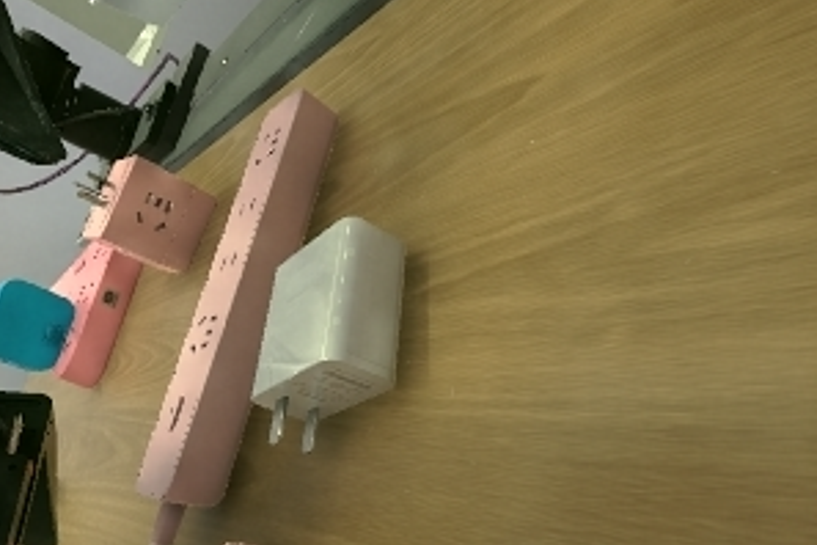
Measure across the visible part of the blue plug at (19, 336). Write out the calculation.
True span ≈ 6.6 cm
Edge pixels: (8, 366), (40, 286)
Span in pixels = √((40 − 8)² + (366 − 286)²) = 86 px
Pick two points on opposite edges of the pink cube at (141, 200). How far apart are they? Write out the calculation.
True span ≈ 6.3 cm
Edge pixels: (119, 252), (156, 165)
Span in pixels = √((156 − 119)² + (252 − 165)²) = 95 px
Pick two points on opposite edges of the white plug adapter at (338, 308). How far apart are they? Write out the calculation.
True span ≈ 8.1 cm
Edge pixels: (310, 451), (357, 217)
Span in pixels = √((357 − 310)² + (451 − 217)²) = 239 px
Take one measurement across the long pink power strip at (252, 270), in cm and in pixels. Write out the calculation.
True span ≈ 21.7 cm
Edge pixels: (161, 544), (311, 93)
Span in pixels = √((311 − 161)² + (544 − 93)²) = 475 px
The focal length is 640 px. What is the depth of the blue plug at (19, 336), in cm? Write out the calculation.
Distance from the camera = focal length × true span / span in pixels = 640 × 6.6 / 86 = 49.1 cm
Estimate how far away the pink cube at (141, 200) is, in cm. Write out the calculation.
Distance from the camera = focal length × true span / span in pixels = 640 × 6.3 / 95 = 42.4 cm
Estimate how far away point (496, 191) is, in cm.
20.7
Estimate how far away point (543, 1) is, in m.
0.227
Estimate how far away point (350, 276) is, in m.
0.208
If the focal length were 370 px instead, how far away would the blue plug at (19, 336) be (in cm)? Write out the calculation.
Distance from the camera = focal length × true span / span in pixels = 370 × 6.6 / 86 = 28.4 cm
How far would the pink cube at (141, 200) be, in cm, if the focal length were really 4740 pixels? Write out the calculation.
Distance from the camera = focal length × true span / span in pixels = 4740 × 6.3 / 95 = 314.3 cm
